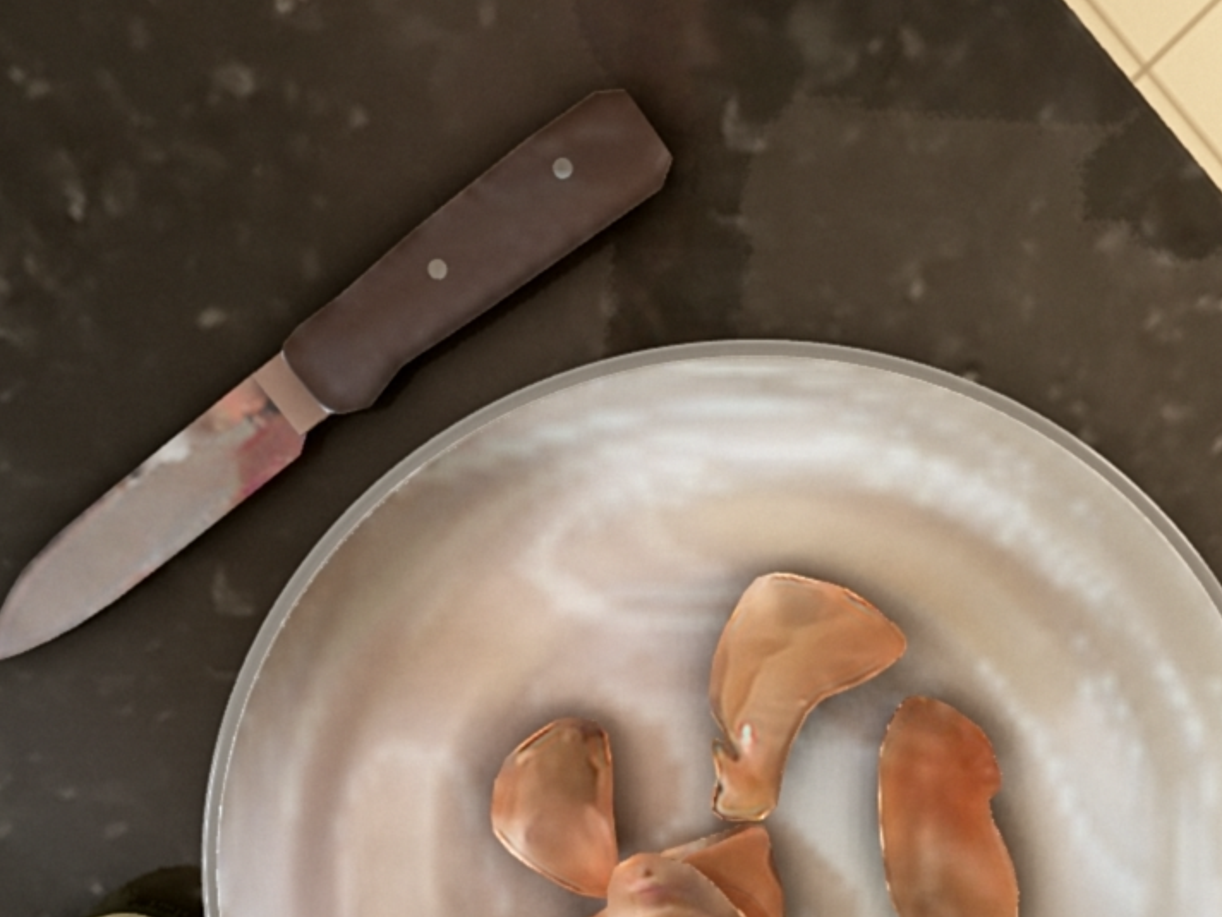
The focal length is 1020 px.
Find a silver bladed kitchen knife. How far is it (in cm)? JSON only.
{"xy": [134, 522], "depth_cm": 22.1}
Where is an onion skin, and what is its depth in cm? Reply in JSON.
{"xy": [764, 689], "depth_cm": 21.2}
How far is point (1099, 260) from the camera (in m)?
0.219
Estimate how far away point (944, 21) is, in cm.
21.1
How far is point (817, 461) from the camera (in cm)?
19.6
